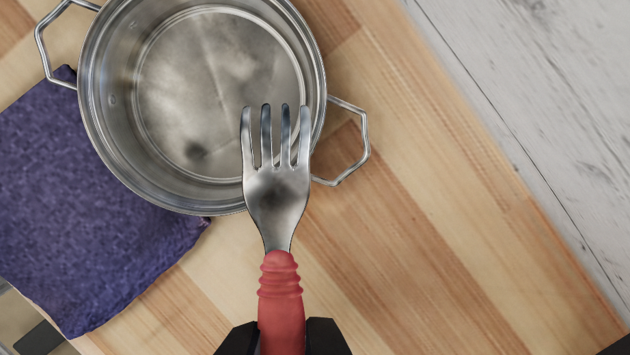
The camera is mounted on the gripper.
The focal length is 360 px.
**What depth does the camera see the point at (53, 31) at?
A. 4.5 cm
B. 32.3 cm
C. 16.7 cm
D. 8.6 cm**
C

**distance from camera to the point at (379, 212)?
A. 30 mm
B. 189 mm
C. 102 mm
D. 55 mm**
B

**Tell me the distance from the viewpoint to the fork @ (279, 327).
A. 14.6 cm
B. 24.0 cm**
A

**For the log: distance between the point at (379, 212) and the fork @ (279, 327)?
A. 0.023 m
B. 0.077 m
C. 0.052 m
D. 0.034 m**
B

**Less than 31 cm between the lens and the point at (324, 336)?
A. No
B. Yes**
B

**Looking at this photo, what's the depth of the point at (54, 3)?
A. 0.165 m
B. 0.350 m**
A

